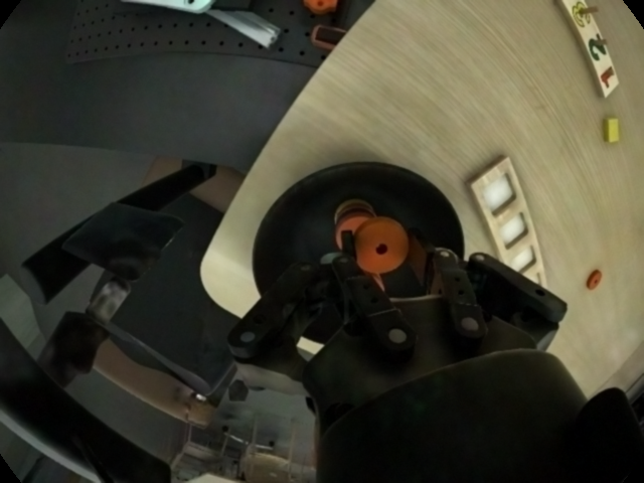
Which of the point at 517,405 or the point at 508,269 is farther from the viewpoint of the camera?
the point at 508,269

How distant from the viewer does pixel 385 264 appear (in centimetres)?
16.9

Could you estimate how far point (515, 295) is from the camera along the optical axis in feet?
0.307

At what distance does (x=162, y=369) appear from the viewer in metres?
0.482

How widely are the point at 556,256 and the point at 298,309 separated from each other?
37.3 centimetres

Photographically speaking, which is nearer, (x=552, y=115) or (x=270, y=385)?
(x=270, y=385)

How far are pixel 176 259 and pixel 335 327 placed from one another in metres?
0.362

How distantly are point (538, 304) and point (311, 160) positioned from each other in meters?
0.200

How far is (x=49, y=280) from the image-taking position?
0.105 meters

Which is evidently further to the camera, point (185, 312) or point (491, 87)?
point (185, 312)

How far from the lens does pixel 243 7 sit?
0.195 m

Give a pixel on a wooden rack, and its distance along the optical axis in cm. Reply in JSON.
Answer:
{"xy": [510, 222], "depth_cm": 24.2}

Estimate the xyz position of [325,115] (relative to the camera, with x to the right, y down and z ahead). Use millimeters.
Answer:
(3, -107, 208)

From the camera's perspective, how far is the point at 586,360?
0.415m

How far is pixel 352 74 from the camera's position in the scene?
0.630 ft

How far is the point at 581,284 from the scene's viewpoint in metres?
0.292

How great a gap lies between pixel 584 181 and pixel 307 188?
1.163 feet

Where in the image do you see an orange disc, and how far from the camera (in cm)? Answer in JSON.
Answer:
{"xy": [382, 227], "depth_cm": 15.8}

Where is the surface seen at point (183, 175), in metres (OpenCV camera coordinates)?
(-0.178, -0.085, 0.303)
